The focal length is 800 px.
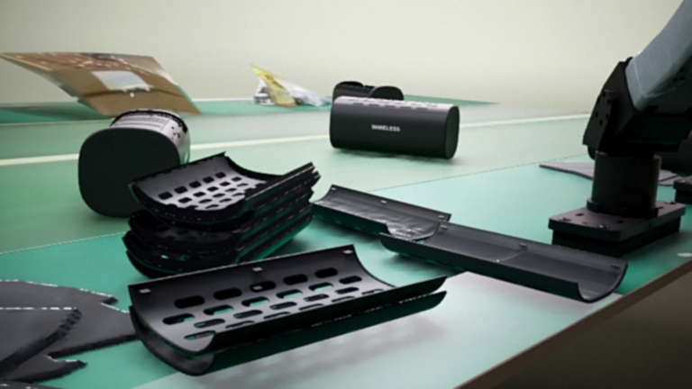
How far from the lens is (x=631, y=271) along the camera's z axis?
683mm

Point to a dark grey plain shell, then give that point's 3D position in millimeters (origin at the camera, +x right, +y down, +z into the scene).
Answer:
(480, 256), at (116, 53, 687)

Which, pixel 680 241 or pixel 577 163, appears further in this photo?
pixel 577 163

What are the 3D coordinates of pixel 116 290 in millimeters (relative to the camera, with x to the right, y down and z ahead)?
(-162, 68, 561)

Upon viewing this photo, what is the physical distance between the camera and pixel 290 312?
49.4cm

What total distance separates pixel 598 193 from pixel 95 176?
49.3 centimetres

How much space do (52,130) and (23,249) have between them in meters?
0.870

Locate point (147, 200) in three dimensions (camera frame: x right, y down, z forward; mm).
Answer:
(-144, 4, 576)

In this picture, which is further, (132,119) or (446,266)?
(132,119)

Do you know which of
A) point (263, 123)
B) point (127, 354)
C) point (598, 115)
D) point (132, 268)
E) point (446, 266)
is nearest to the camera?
point (127, 354)

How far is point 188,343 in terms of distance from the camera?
435 mm

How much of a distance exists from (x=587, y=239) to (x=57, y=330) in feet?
1.580

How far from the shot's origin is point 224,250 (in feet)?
1.845

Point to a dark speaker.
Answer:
[350,114]

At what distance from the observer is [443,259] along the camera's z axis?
0.639 m

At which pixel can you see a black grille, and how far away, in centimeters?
(314,335), 44.8 centimeters

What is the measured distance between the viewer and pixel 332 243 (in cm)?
72.6

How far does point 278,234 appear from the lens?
64.4 centimetres

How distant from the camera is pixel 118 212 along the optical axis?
774mm

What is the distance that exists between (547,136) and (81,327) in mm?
1487
